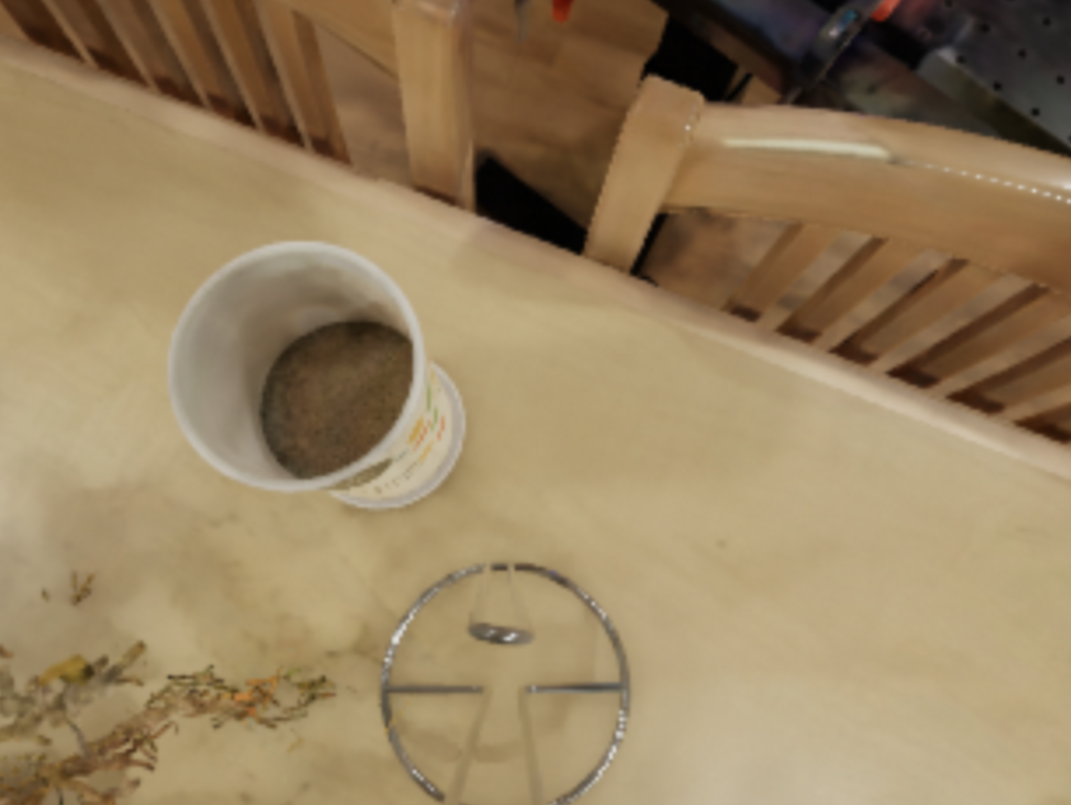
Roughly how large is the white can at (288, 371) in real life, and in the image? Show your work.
True size ≈ 9.3 cm
Opposite edges: (168, 371), (434, 371)
Apparent size = 434 - 168 = 266 px
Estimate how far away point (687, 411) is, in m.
0.432
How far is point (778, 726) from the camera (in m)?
0.408
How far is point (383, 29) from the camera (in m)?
0.378
